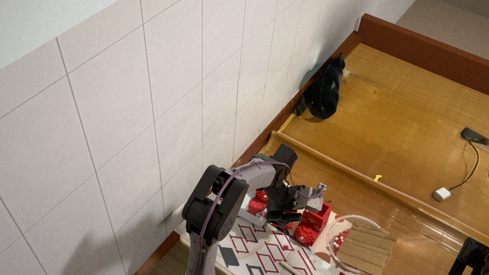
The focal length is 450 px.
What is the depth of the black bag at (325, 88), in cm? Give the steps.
True size: about 15.4 cm
Opposite edges: (316, 79), (338, 101)
Apparent size = sqrt((338 - 316)^2 + (101 - 79)^2) = 31 px
Distance = focal length * true size / apparent size = 450 * 15.4 / 31 = 223.5 cm
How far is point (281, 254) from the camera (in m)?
1.273
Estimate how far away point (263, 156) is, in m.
1.101
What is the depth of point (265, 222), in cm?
134.2
